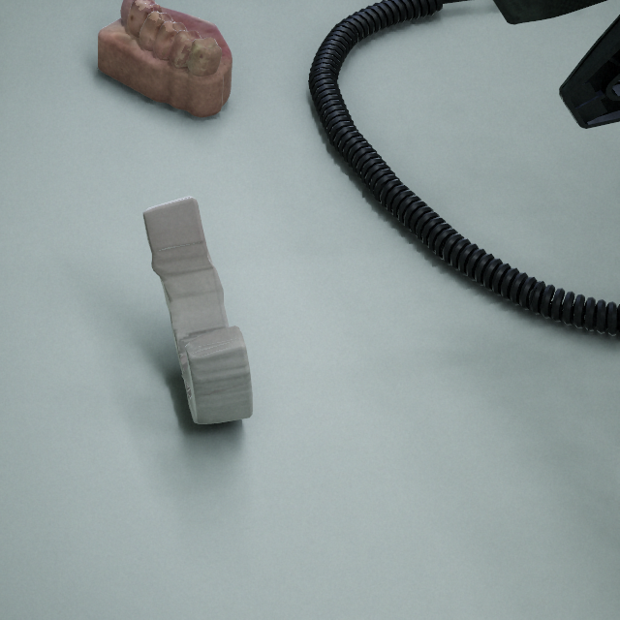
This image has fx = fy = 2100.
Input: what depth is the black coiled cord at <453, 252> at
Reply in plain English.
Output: Looks like 66.2 centimetres.
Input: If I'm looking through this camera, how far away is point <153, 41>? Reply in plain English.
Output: About 72.4 centimetres.
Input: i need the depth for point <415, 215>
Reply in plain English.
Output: Estimated at 67.5 centimetres.
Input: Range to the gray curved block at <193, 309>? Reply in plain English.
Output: The camera is 60.9 centimetres from the gray curved block at <193, 309>.
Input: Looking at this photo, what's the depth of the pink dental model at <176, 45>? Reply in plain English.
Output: 71.6 centimetres or so.
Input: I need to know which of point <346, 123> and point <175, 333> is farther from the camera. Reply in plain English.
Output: That would be point <346, 123>.
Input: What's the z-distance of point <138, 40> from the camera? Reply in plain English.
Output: Estimated at 73.3 centimetres.
